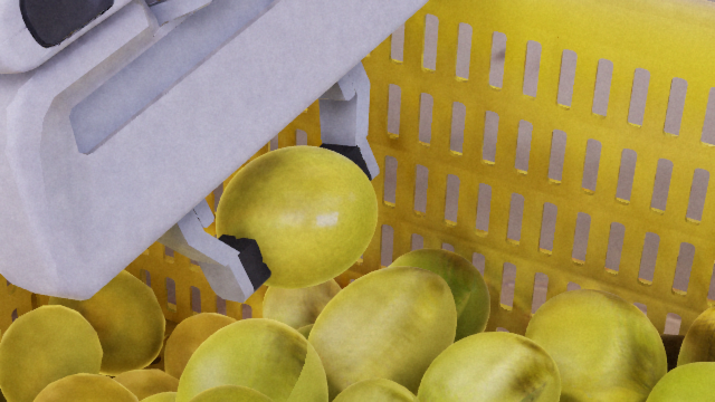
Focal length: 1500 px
What's the depth to the spot at pixel (415, 220)?
It's about 69.8 cm away.
Looking at this photo, what's the depth of the spot at pixel (108, 159)?
Depth: 46.2 cm.
Say whether the spot at pixel (208, 5) is located less than 100 cm from the camera that shot this. True or false?
True.
Need depth of the spot at pixel (553, 26) from the camera.
Maybe 61.3 cm.
